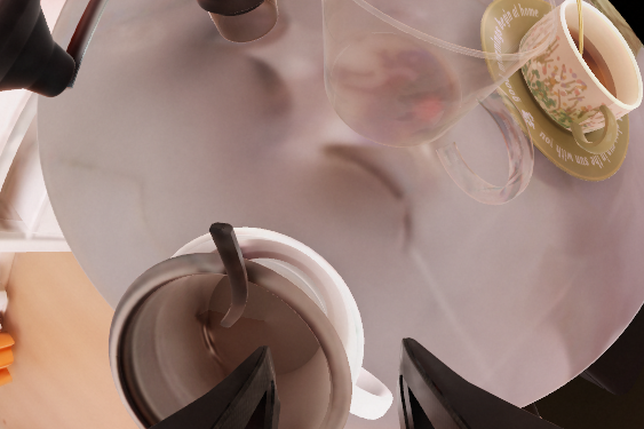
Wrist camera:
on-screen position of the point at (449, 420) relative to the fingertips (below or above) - Below
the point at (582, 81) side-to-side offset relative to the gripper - Right 15.8 cm
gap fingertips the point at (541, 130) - 20.3 cm
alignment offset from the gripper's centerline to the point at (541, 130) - Right 15.0 cm / up 8.0 cm
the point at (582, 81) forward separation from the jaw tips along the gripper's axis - 7.7 cm
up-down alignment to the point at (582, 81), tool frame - Up 11.7 cm
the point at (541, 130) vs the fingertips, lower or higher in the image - Higher
